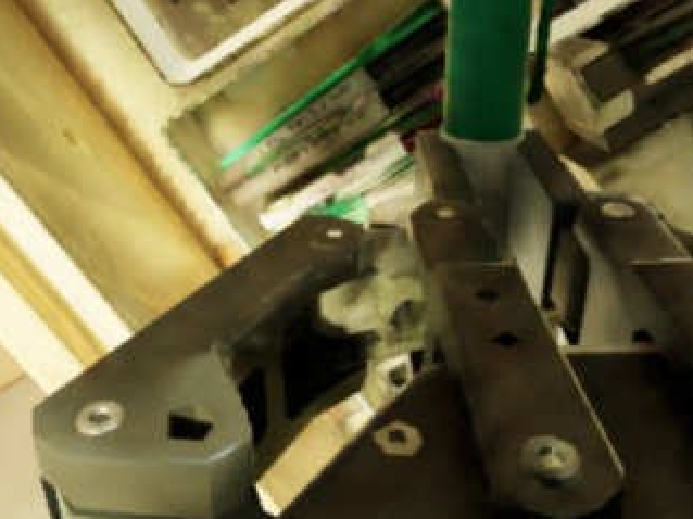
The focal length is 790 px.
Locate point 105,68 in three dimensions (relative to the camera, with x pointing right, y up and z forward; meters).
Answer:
(-0.127, 0.100, 0.397)

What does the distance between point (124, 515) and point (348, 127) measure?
1.014 ft

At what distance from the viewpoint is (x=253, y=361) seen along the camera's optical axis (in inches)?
4.01

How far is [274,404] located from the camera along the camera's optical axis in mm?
110

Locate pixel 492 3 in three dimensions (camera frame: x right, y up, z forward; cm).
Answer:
(2.6, 4.7, 14.2)

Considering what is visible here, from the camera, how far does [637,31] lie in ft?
1.14

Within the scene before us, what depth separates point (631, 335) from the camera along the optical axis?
106 millimetres

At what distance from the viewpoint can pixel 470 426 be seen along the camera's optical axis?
0.08 meters

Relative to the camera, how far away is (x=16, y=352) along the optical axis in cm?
29.0

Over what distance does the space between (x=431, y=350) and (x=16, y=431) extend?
1176 millimetres

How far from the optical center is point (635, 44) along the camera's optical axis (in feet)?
1.13

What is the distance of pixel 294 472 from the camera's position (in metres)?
0.40

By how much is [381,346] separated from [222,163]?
284 millimetres

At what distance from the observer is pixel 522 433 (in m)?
0.08

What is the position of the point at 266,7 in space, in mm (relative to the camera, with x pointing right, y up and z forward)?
(-42, 129, 391)

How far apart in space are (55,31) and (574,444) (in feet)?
1.24
